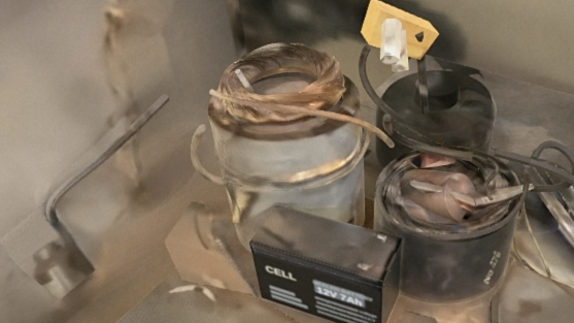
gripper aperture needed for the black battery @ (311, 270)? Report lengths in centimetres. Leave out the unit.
11.2
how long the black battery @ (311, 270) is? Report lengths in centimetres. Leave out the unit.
17.0
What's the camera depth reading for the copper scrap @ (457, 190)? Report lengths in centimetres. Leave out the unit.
64.2
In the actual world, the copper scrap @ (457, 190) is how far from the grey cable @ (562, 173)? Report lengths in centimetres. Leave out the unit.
10.5
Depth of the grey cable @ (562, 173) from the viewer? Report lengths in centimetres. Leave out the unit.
61.3
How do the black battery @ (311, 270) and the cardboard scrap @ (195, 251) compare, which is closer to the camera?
black battery
